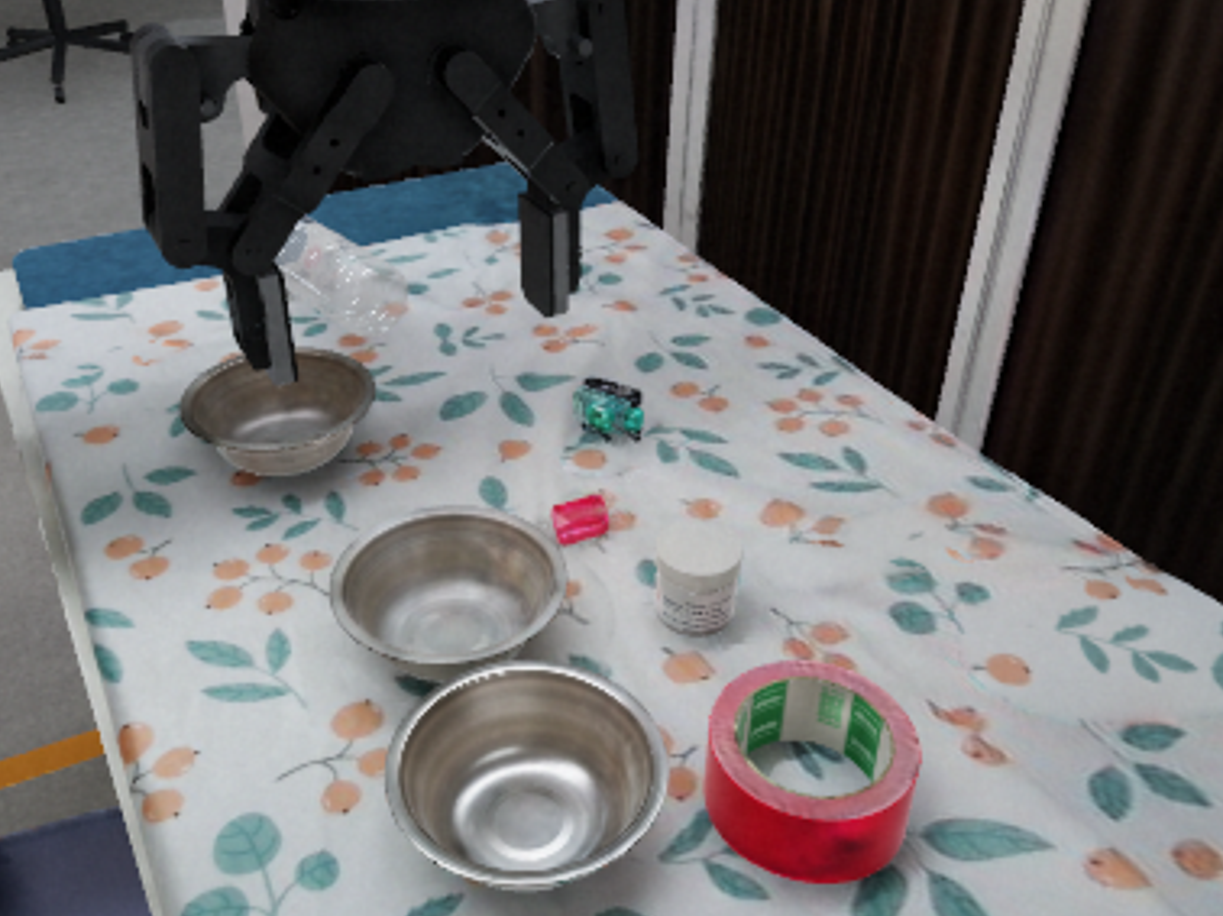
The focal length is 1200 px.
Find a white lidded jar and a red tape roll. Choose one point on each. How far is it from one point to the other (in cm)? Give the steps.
White lidded jar: at (690, 603), depth ≈ 69.3 cm
Red tape roll: at (820, 707), depth ≈ 62.6 cm
Difference across the image ≈ 7.5 cm
Depth difference = 69.3 - 62.6 = 6.7 cm
Total distance = √(difference across the image² + depth difference²) = √(7.5² + 6.7²) = 10.1 cm
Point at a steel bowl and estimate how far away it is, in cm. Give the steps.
Pixel: (496, 587)
Edge pixels: (340, 626), (559, 550)
Size in the image = √((559 - 340)² + (626 - 550)²) = 232 px
Real size ≈ 13.4 cm
Depth = focal length × real size / size in the image = 1200 × 13.4 / 232 = 69.3 cm
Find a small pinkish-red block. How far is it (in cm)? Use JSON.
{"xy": [577, 522], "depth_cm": 78.2}
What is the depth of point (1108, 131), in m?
0.810
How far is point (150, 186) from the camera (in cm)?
33.0
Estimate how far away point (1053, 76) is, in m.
0.813
